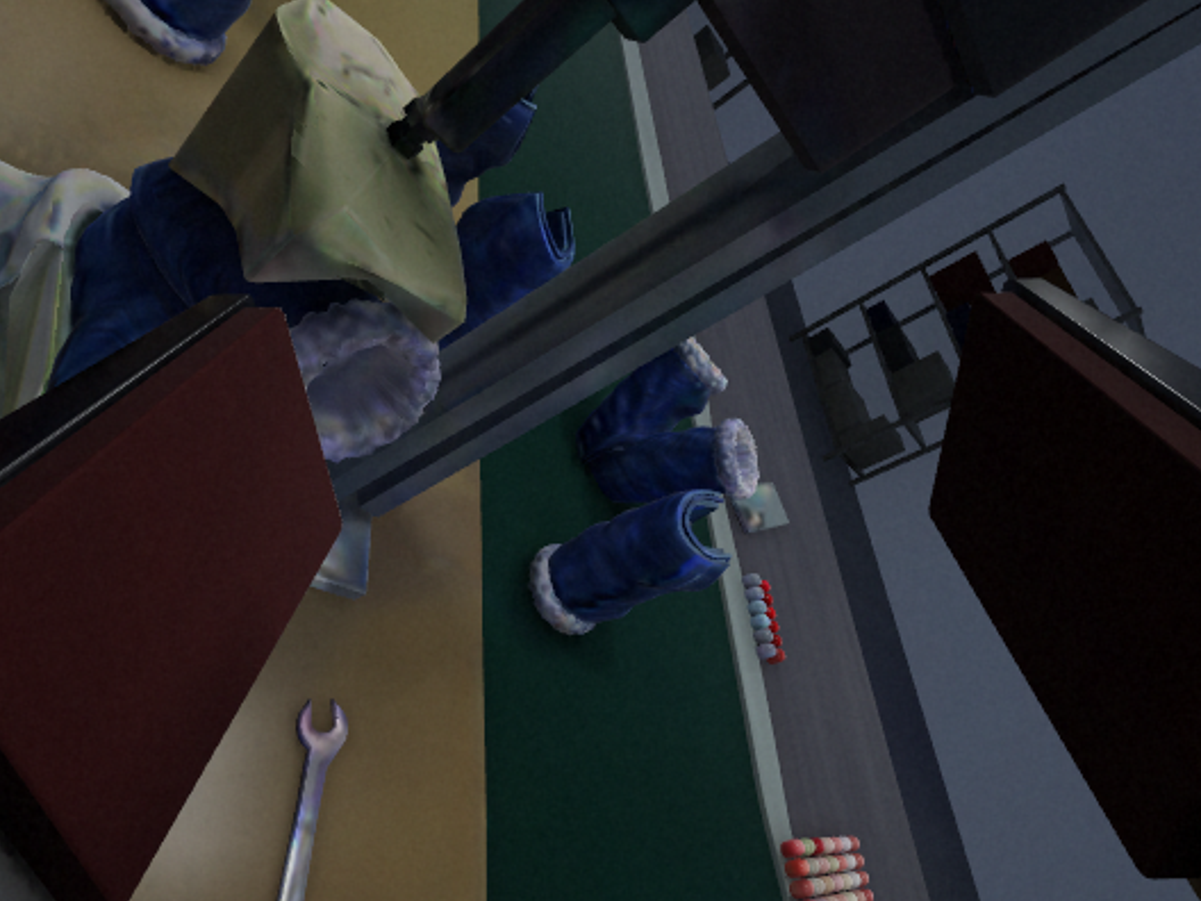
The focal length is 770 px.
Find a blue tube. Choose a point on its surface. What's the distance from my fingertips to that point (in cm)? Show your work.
Where the fingertips would meet: at (634, 417), depth ≈ 7.4 cm
Blue tube: at (649, 533), depth ≈ 54.4 cm
Ahead = object depth − fingertip depth = 54.4 − 7.4 = 47.0 cm
Right of the fingertips ≈ -0.2 cm
Down from the fingertips ≈ 2.0 cm
Straight-line distance = √(ahead² + right² + down²) = √(47.0² + (-0.2)² + 2.0²) = 47.0 cm
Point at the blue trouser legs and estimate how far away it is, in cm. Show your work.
Pixel: (606, 431)
Edge pixels: (577, 446), (711, 364)
Span in the image = √((711 − 577)² + (446 − 364)²) = 157 px
True span ≈ 14.4 cm
Depth = focal length × true span ÷ span in the image = 770 × 14.4 ÷ 157 = 70.6 cm
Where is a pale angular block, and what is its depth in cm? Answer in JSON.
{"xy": [294, 133], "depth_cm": 24.8}
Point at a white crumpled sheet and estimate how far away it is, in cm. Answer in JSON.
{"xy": [10, 215], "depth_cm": 33.1}
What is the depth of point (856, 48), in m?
0.27
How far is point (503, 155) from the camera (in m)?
0.59
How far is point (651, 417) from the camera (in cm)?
69.8
